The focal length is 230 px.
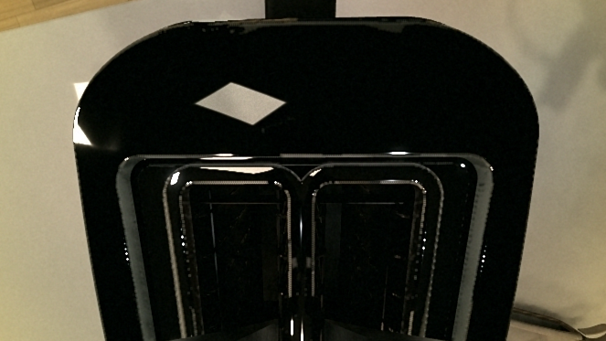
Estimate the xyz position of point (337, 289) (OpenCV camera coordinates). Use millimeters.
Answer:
(33, 116, 216)

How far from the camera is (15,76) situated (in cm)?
23.9

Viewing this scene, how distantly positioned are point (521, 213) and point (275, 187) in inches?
6.02

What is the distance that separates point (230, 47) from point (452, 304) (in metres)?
0.138

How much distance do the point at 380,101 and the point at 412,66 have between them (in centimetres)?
1.6

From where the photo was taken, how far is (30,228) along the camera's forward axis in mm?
270

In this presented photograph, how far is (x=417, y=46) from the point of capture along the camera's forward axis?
80 millimetres

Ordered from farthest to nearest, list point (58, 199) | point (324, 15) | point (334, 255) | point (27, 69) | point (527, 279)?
point (527, 279) > point (58, 199) > point (27, 69) > point (334, 255) > point (324, 15)

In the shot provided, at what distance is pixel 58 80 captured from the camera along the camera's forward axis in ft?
0.789

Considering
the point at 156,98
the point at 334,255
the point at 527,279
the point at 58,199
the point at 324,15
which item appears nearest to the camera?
the point at 156,98

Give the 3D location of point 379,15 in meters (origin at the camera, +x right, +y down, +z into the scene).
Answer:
(0.077, -0.156, 0.236)

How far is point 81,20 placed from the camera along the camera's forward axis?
0.231 meters

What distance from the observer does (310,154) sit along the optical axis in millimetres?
81

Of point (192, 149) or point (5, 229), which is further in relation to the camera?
point (5, 229)

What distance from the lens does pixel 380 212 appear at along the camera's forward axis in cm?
13.7

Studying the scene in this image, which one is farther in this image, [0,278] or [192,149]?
[0,278]

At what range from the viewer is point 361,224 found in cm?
18.0

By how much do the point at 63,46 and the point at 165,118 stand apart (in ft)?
0.928

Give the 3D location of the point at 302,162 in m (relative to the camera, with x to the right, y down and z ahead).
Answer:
(-0.001, -0.003, 0.088)

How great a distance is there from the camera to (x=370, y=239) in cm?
15.6

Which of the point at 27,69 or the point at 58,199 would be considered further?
the point at 58,199

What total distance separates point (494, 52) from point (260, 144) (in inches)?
3.35

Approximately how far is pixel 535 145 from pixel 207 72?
0.116 m
